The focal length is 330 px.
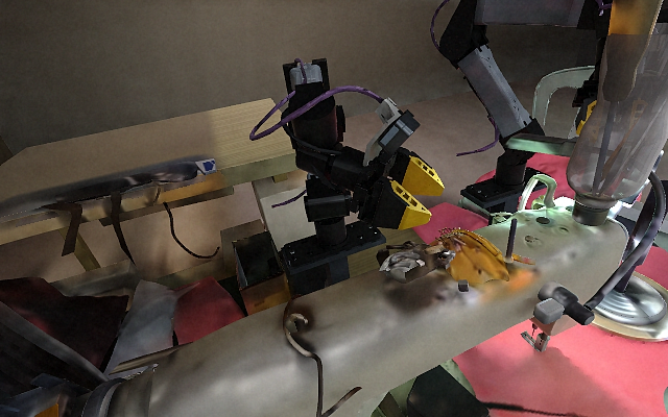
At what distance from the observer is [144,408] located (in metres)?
0.244

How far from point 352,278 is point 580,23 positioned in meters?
0.606

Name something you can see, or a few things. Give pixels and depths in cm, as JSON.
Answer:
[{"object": "open box", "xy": [259, 288], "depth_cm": 82.3}]

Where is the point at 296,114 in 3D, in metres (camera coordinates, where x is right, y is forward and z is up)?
(-0.040, 0.358, 0.102)

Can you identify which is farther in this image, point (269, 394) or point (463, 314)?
point (463, 314)

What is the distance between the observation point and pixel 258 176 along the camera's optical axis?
100.6cm

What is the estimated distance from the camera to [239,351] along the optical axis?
0.824ft

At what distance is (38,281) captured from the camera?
1.028 m

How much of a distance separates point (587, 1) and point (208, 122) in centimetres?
130.1

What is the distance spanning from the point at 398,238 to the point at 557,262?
0.948 m

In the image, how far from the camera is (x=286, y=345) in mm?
251

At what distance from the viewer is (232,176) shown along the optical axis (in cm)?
98.4

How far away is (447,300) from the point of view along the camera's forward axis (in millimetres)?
272

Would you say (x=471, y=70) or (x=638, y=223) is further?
(x=471, y=70)

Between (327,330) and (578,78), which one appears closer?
(327,330)

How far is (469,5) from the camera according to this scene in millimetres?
647

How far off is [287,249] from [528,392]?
457mm

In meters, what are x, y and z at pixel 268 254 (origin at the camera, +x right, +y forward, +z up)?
(-0.205, 1.041, -0.146)
